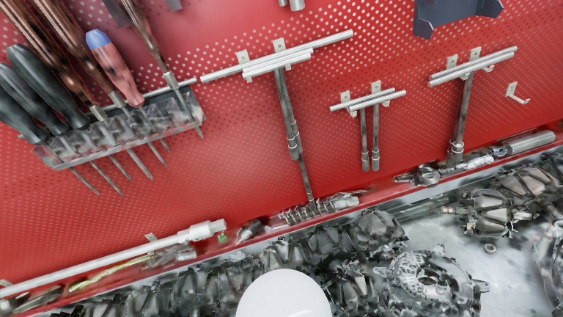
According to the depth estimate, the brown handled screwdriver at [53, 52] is 9.7 in from the camera.
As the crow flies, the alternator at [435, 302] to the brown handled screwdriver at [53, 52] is 20.3 in.
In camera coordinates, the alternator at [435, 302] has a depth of 14.3 in.
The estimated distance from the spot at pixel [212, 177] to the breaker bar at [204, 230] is 3.7 in.
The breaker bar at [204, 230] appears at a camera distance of 17.3 in.
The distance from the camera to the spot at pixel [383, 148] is 17.4 in.
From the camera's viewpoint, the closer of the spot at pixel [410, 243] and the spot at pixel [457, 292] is the spot at pixel [457, 292].
